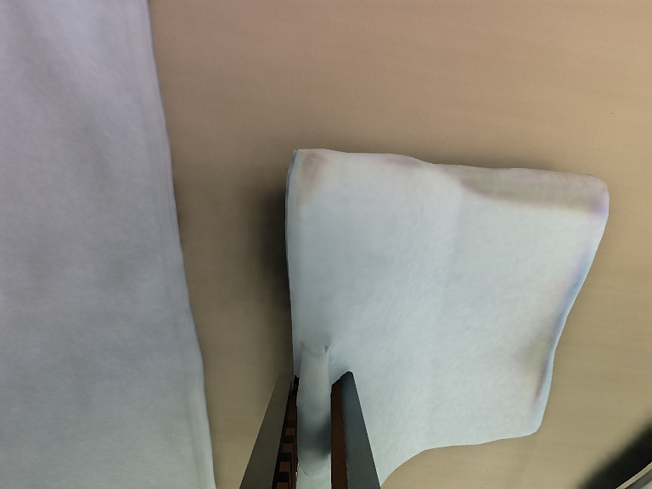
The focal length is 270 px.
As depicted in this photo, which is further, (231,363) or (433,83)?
(231,363)

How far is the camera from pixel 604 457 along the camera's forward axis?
0.487ft

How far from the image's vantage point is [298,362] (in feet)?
0.256

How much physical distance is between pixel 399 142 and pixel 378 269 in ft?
0.201

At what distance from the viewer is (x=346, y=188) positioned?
2.70 inches

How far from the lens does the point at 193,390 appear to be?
13.3 centimetres

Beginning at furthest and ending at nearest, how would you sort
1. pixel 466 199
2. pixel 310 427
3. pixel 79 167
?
pixel 79 167 > pixel 466 199 > pixel 310 427

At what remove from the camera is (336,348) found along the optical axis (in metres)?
0.076

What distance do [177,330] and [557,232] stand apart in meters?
0.167

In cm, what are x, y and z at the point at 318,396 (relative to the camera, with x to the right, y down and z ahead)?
(-0.2, 3.8, 6.7)

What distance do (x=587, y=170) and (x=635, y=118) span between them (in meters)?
0.026

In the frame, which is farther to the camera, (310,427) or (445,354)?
(445,354)

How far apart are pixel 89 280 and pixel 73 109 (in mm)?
72

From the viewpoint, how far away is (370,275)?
0.079m

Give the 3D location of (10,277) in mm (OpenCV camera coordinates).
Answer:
(-145, 15, 122)

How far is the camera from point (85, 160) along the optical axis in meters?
0.111

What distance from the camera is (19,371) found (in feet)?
0.434
